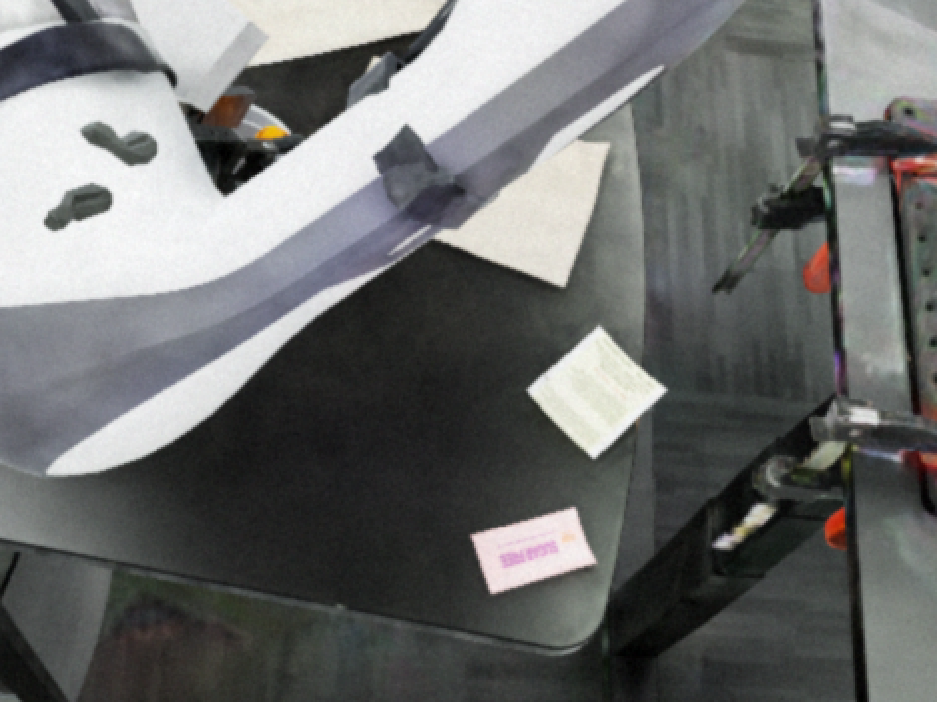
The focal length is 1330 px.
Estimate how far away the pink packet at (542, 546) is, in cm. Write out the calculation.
True span ~ 6.2 cm
Edge pixels: (480, 565), (583, 534)
Apparent span = sqrt((583 - 480)**2 + (565 - 534)**2) = 108 px
Distance = focal length * true span / apparent span = 1330 * 6.2 / 108 = 76.4 cm
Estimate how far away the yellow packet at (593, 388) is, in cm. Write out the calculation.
True span ~ 5.6 cm
Edge pixels: (564, 357), (629, 425)
Apparent span = sqrt((629 - 564)**2 + (425 - 357)**2) = 94 px
Distance = focal length * true span / apparent span = 1330 * 5.6 / 94 = 79.2 cm
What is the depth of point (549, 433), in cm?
77.3
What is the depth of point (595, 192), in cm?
83.2
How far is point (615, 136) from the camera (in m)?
0.855
